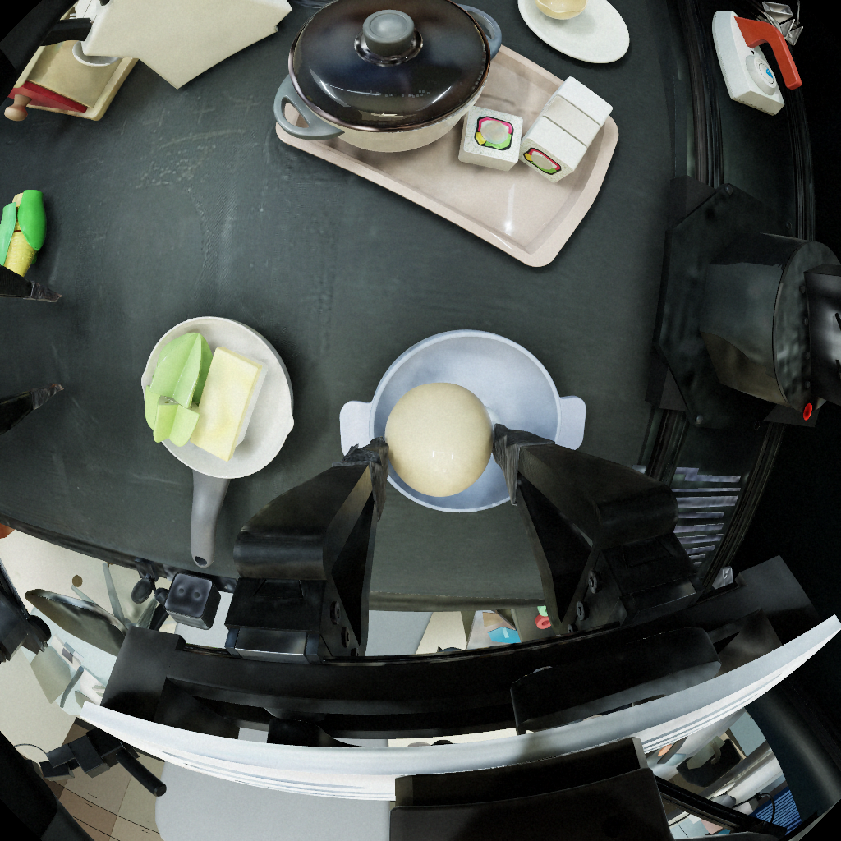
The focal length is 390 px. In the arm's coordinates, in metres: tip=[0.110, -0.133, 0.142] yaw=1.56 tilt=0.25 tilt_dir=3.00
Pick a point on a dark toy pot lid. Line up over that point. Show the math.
Dark toy pot lid: at (402, 52)
Where the gripper would land: (419, 372)
Gap right in the image ≈ 0.002 m
Gap up in the image ≈ 0.196 m
Image right, in the arm's axes = (cos(yaw), sin(yaw)) = (cos(1.56), sin(1.56)) = (0.011, 1.000)
Image up, in the arm's axes = (-sin(yaw), cos(yaw)) = (-1.000, 0.011)
Move = gap right · image right + gap up · image up = 0.002 · (0.011, 1.000) + 0.196 · (-1.000, 0.011) = (-0.196, 0.004) m
Goal = tip + move = (0.110, -0.133) + (-0.196, 0.004) = (-0.086, -0.129) m
Length of the move = √((-0.196)² + 0.004²) = 0.196 m
Lined up to begin with (within 0.02 m)? 0.196 ≥ 0.02, so no
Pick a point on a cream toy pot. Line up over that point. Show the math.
Cream toy pot: at (286, 88)
Where the gripper would land: (419, 372)
Gap right in the image ≈ -0.067 m
Gap up in the image ≈ 0.195 m
Image right, in the arm's axes = (cos(yaw), sin(yaw)) = (cos(1.56), sin(1.56)) = (0.011, 1.000)
Image up, in the arm's axes = (-sin(yaw), cos(yaw)) = (-1.000, 0.011)
Move = gap right · image right + gap up · image up = -0.067 · (0.011, 1.000) + 0.195 · (-1.000, 0.011) = (-0.196, -0.065) m
Goal = tip + move = (0.110, -0.133) + (-0.196, -0.065) = (-0.086, -0.198) m
Length of the move = √((-0.196)² + (-0.065)²) = 0.206 m
Lined up to begin with (within 0.02 m)? 0.206 ≥ 0.02, so no
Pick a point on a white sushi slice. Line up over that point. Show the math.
White sushi slice: at (544, 153)
Where the gripper would land: (419, 372)
Gap right in the image ≈ 0.090 m
Gap up in the image ≈ 0.146 m
Image right, in the arm's axes = (cos(yaw), sin(yaw)) = (cos(1.56), sin(1.56)) = (0.011, 1.000)
Image up, in the arm's axes = (-sin(yaw), cos(yaw)) = (-1.000, 0.011)
Move = gap right · image right + gap up · image up = 0.090 · (0.011, 1.000) + 0.146 · (-1.000, 0.011) = (-0.145, 0.092) m
Goal = tip + move = (0.110, -0.133) + (-0.145, 0.092) = (-0.035, -0.041) m
Length of the move = √((-0.145)² + 0.092²) = 0.172 m
Lined up to begin with (within 0.02 m)? 0.172 ≥ 0.02, so no
